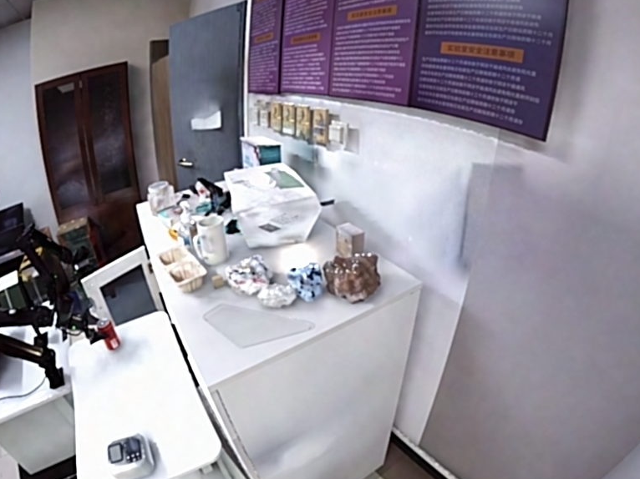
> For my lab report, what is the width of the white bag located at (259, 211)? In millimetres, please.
241
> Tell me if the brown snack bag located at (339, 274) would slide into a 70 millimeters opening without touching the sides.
No.
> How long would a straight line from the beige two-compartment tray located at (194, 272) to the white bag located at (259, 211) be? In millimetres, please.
249
